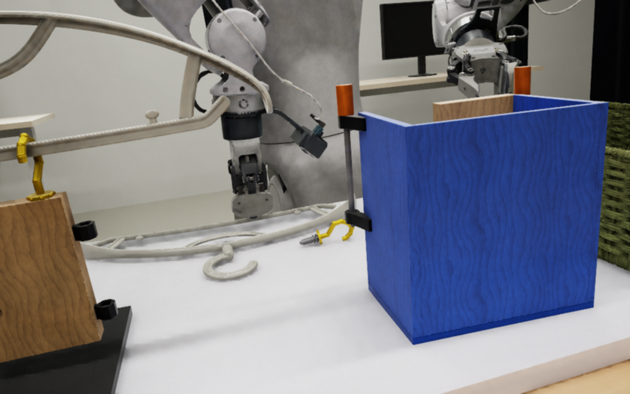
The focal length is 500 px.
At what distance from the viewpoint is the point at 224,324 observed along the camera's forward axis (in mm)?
476

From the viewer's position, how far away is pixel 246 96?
667mm

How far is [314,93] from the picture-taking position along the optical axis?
0.884 meters

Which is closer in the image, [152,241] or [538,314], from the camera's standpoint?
[538,314]

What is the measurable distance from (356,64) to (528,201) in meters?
0.596

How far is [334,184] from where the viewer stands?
0.914 meters

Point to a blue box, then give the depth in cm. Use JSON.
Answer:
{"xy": [474, 236], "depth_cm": 39.7}

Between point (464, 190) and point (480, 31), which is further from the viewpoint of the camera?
point (480, 31)

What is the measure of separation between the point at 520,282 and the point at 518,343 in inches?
1.96

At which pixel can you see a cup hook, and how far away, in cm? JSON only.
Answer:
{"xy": [34, 197], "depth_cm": 37.2}

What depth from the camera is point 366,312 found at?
1.550ft

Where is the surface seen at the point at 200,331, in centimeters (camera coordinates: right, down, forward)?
(-10.6, 12.5, 46.6)

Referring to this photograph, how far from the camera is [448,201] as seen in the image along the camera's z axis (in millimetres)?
384

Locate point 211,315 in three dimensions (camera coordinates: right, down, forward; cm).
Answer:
(-10.2, 11.7, 49.5)

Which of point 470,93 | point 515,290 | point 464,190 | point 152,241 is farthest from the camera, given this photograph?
point 152,241

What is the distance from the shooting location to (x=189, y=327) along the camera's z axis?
0.475 m

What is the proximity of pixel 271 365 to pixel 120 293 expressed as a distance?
0.800 ft

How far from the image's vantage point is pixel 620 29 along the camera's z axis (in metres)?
1.915

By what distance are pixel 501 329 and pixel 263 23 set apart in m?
0.482
